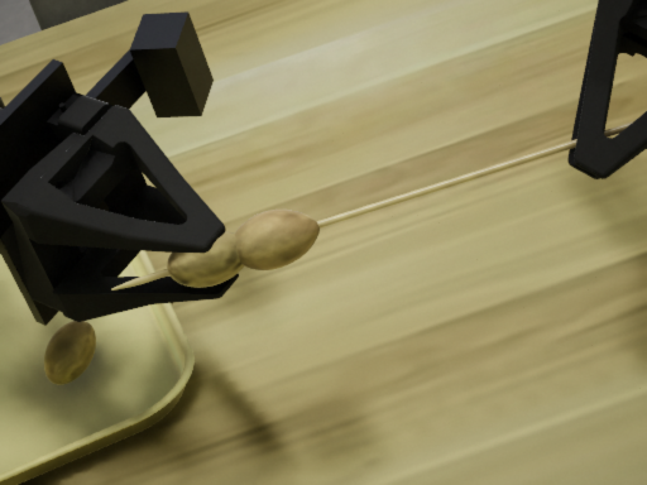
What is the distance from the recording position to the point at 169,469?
2.836 feet

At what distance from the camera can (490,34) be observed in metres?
1.085

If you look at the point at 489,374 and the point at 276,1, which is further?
the point at 276,1

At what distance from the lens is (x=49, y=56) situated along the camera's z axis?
3.964ft

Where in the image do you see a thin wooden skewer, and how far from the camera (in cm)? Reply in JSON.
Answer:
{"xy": [442, 185], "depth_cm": 78.8}

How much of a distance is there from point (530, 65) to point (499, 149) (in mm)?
77

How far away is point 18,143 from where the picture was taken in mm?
819

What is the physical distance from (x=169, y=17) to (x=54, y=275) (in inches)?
5.27

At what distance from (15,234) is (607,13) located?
0.262 m

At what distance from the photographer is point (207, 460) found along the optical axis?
2.828 ft

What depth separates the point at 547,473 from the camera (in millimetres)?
798

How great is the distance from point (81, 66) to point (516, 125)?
308 millimetres

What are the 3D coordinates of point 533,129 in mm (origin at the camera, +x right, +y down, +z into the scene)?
(107, -58, 999)

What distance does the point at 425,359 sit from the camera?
877 mm

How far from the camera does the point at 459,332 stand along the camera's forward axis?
2.904ft

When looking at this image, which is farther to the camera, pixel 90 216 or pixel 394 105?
pixel 394 105

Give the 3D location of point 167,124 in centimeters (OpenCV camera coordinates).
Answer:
(-8.8, -6.7, 110.3)

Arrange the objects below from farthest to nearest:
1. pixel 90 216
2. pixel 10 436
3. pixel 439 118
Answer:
1. pixel 439 118
2. pixel 10 436
3. pixel 90 216
